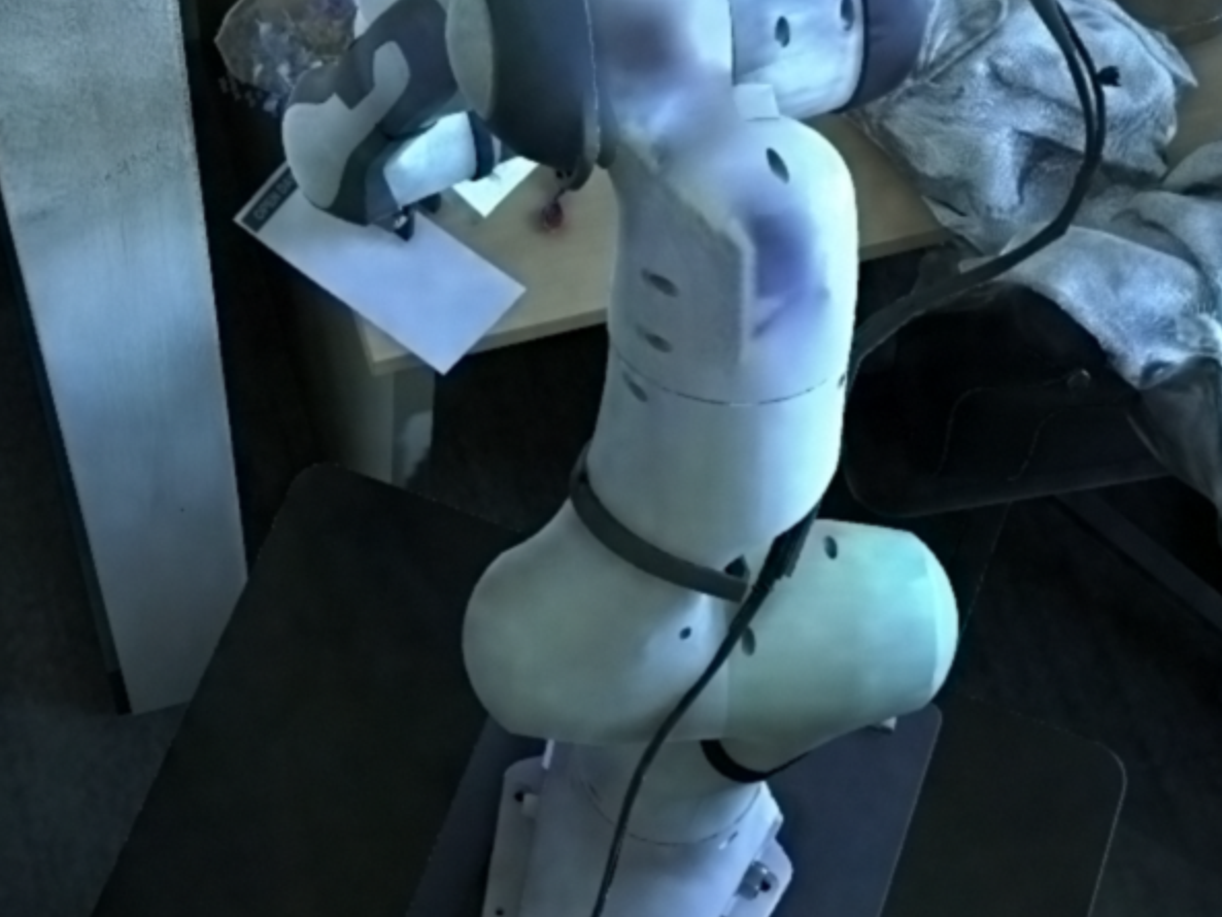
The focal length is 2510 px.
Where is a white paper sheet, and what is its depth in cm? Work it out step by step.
Pixel: (413, 291)
Edge pixels: (272, 177), (484, 331)
Span in pixels = sqrt((484 - 272)^2 + (331 - 177)^2) = 262 px
Physical span ≈ 19.9 cm
Depth = focal length * physical span / span in pixels = 2510 * 19.9 / 262 = 190.6 cm
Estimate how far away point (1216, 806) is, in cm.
244.3
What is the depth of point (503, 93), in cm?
111.6
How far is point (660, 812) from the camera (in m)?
1.40
